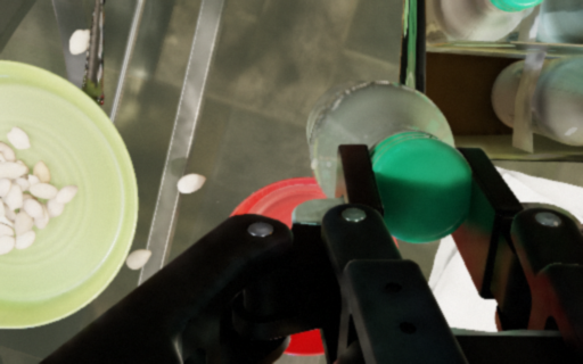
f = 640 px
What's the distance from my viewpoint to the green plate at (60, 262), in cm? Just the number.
46.1

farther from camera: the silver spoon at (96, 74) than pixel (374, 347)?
yes

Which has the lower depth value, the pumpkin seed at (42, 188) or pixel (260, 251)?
pixel (260, 251)

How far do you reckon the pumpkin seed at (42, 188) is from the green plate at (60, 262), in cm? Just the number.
5.6

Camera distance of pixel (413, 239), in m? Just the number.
0.151

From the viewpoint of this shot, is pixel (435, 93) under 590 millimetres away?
yes

